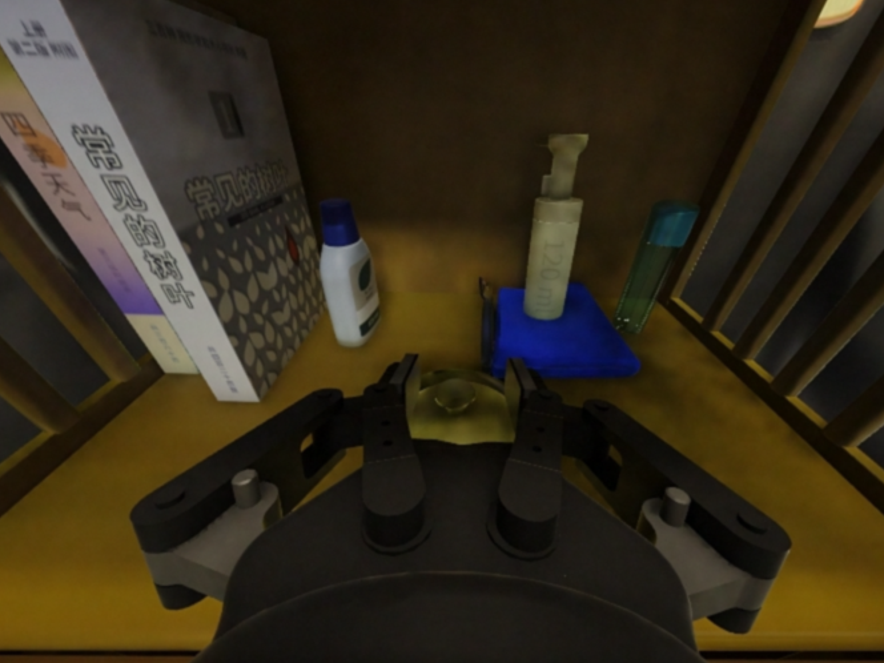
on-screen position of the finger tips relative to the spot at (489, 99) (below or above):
below
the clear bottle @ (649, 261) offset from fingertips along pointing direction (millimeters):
175
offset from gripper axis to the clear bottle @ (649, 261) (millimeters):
184 to the right, then 44 up
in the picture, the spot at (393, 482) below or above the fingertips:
below
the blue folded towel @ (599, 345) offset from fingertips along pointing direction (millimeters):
138
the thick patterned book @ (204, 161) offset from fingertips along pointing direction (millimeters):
73
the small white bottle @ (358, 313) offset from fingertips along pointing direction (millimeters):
149
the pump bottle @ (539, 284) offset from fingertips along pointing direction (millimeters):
193
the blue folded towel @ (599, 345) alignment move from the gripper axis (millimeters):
130 to the right, then 31 down
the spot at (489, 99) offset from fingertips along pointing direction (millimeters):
217
